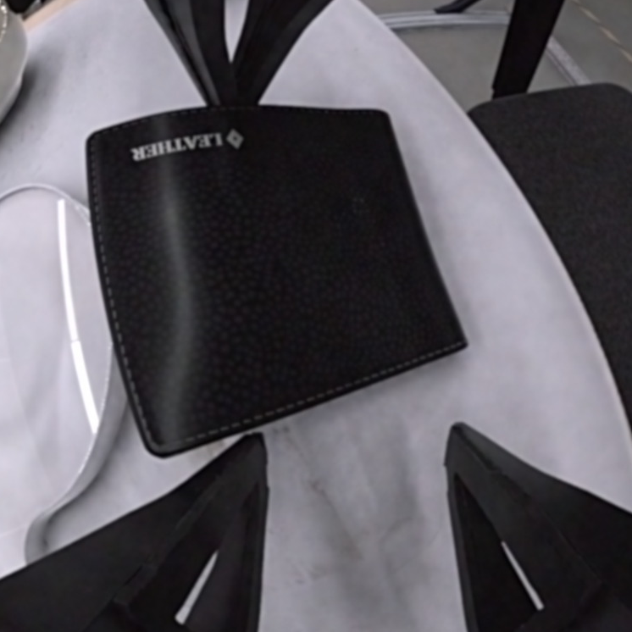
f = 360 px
Based on this photo, what's the distance between the surface at x=292, y=231 and the black leather wallet at pixel x=283, y=278?

15 mm

Please tell me the depth of the surface at x=218, y=58 as seen from the camera.
A) 58 mm
B) 123 mm
C) 85 mm

C) 85 mm

does the black leather wallet at pixel x=283, y=278 sit further than 210 mm away from the lens
A) No
B) Yes

A) No

how far between the surface at x=617, y=262 and the surface at x=218, y=58
A) 298 mm
B) 463 mm

B) 463 mm

Work out which of the surface at x=3, y=336 and the surface at x=336, y=389 is closer to the camera.
A) the surface at x=3, y=336
B) the surface at x=336, y=389

B) the surface at x=336, y=389

